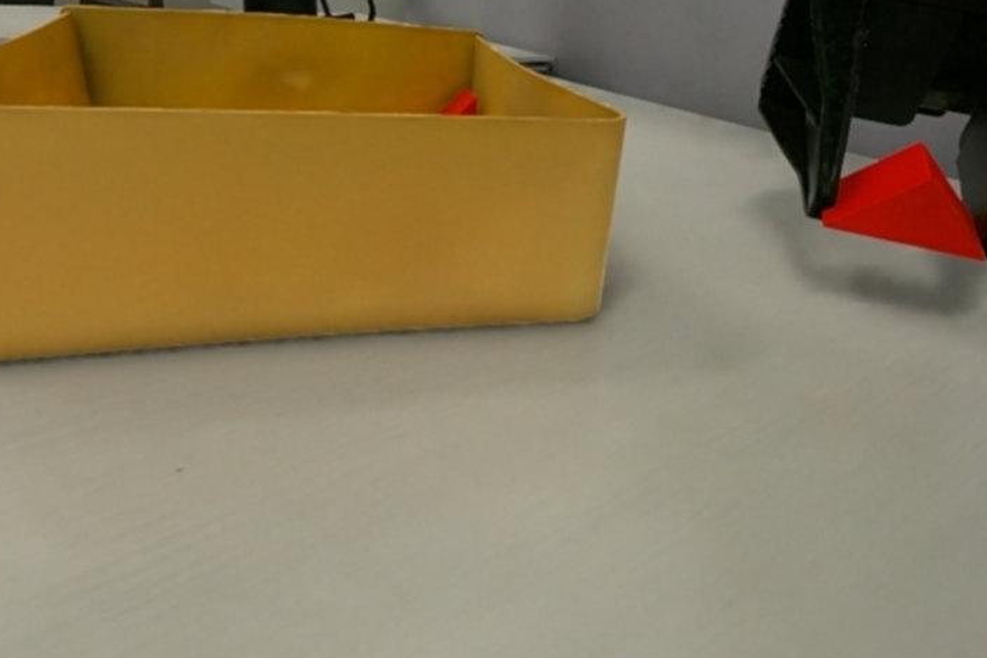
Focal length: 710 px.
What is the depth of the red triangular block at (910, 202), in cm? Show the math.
Actual span ≈ 3.3 cm
Edges: (902, 243), (924, 143)
Apparent span = √((924 - 902)² + (243 - 143)²) = 102 px
Depth = focal length × actual span / apparent span = 710 × 3.3 / 102 = 23.0 cm
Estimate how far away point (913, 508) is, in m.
0.149
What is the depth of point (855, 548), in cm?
13.7
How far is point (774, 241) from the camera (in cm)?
29.6
